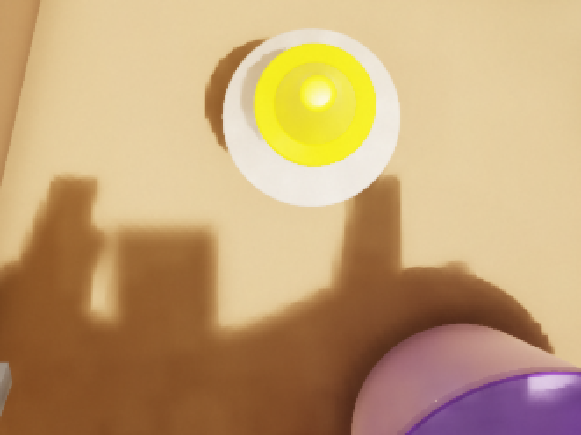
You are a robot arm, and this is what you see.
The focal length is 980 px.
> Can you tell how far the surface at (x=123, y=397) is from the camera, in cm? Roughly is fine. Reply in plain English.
29 centimeters, roughly.
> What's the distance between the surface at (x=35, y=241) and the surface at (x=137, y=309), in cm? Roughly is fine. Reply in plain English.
I'd say 4 centimeters.
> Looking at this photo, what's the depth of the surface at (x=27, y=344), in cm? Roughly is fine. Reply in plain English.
Estimated at 29 centimeters.
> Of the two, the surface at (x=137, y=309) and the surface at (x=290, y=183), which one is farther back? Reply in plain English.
The surface at (x=137, y=309) is more distant.
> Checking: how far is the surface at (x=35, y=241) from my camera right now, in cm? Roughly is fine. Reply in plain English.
Roughly 28 centimeters.
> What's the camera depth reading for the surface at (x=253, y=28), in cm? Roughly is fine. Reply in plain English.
That's 28 centimeters.
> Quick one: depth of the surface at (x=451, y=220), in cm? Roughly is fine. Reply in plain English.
Around 28 centimeters.
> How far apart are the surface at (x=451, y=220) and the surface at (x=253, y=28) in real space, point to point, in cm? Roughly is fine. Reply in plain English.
Looks like 8 centimeters.
